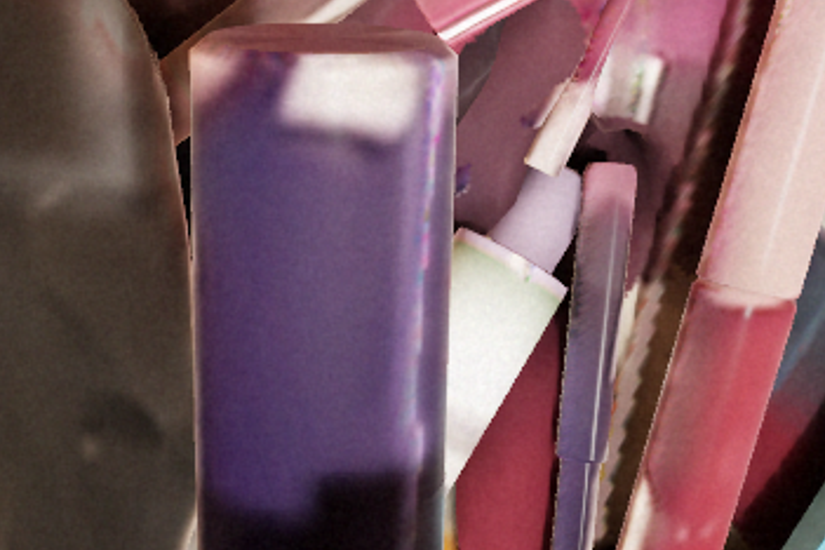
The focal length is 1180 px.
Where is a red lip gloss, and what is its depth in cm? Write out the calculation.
Pixel: (703, 419)
Opposite edges: (637, 479), (735, 507)
Apparent size = sqrt((735 - 637)**2 + (507 - 479)**2) = 102 px
Physical size ~ 1.6 cm
Depth = focal length * physical size / apparent size = 1180 * 1.6 / 102 = 18.5 cm
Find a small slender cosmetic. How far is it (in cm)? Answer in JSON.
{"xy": [553, 153], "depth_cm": 20.1}
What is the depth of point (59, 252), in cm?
18.0
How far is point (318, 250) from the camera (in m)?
0.086
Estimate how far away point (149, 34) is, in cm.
20.6
